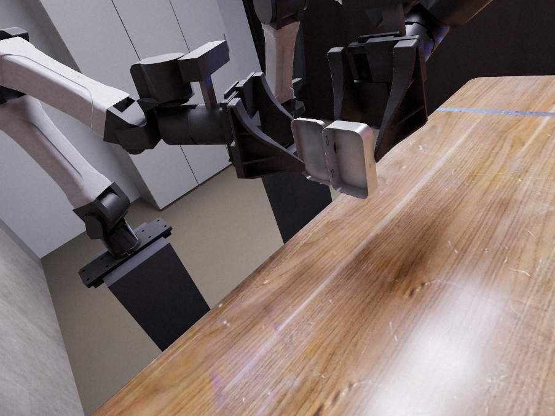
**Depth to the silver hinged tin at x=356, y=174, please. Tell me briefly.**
About 39.5 centimetres from the camera.

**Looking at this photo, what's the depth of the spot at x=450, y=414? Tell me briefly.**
Estimated at 30.0 centimetres.

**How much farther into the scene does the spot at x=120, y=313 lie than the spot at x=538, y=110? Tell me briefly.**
The gap is 106.7 centimetres.

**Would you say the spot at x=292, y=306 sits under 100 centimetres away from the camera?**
Yes

